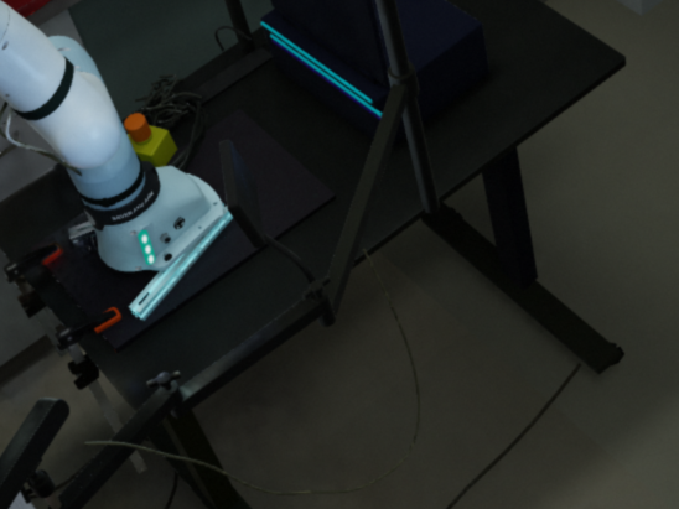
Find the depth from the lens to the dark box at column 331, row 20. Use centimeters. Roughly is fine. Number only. 241
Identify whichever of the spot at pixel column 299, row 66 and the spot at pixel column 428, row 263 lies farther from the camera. spot at pixel column 428, row 263
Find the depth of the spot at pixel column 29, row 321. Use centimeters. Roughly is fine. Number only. 333
